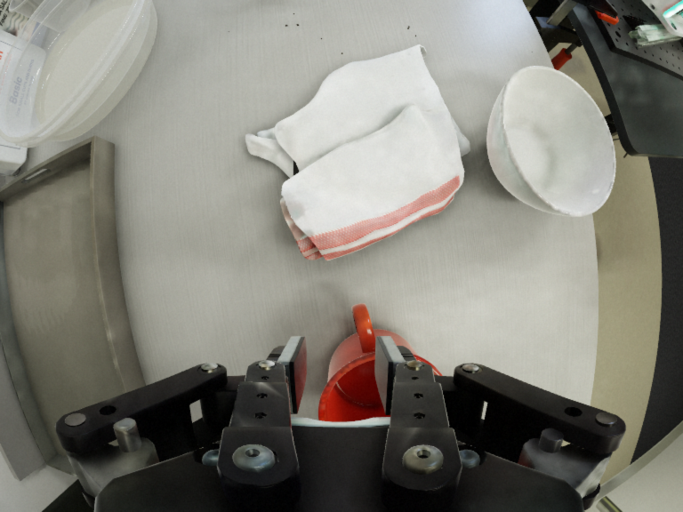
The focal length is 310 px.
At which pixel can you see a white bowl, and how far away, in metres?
[547, 107], 0.227 metres

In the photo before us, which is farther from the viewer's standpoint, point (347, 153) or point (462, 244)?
point (462, 244)

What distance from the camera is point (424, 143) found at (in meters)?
0.227

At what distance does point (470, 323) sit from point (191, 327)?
0.263m

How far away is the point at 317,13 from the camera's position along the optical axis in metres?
0.258

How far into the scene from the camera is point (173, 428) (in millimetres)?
67

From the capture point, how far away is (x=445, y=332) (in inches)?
10.52

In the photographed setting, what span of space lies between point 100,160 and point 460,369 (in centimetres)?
34.4

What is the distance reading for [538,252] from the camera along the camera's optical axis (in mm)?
266

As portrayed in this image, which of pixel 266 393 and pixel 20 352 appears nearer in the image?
pixel 266 393

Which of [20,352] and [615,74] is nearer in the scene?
[615,74]

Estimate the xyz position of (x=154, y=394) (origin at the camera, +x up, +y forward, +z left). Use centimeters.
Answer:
(-3.7, 6.7, 5.0)

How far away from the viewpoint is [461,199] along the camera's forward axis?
264 millimetres

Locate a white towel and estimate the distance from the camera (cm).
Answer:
(396, 148), 23.0 cm

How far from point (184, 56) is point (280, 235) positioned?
0.233 metres

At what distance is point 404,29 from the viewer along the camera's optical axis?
25.9 cm

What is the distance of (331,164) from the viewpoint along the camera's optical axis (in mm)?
232

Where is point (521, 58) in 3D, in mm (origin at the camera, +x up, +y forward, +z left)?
(228, 261, -207)

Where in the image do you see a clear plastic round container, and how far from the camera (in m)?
(121, 65), 0.213 m

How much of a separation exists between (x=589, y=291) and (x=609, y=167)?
146mm
